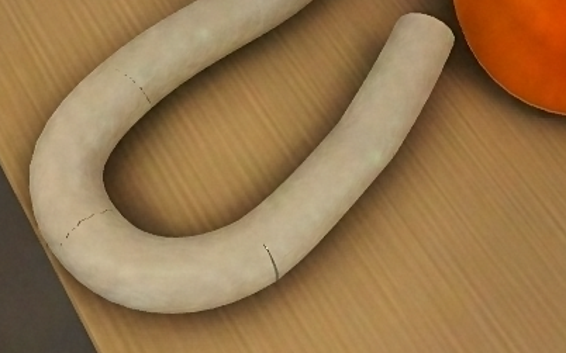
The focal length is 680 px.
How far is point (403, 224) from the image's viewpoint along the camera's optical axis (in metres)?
0.18

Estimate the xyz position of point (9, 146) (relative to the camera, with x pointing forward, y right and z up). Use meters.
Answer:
(0.175, -0.070, 0.008)

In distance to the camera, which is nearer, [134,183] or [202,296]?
[202,296]

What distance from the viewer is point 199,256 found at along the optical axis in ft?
0.49

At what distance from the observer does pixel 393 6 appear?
0.660 feet

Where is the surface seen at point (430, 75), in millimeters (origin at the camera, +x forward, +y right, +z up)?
(172, 38, 26)

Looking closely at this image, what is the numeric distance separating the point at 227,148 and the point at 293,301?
44 millimetres

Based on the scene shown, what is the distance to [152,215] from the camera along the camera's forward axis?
171mm

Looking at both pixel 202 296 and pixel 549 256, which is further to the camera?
pixel 549 256

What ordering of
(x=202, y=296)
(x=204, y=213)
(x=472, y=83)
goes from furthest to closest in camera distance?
1. (x=472, y=83)
2. (x=204, y=213)
3. (x=202, y=296)

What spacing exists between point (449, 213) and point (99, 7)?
11.3 cm

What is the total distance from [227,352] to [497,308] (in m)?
0.07

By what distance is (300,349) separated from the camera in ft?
0.53

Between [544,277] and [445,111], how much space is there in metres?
0.05

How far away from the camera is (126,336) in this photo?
0.16 meters

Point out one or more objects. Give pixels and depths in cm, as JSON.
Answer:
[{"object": "white u-shaped tube", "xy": [347, 153], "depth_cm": 16.0}]

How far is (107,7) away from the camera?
0.633ft

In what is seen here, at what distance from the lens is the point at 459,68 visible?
0.20 m
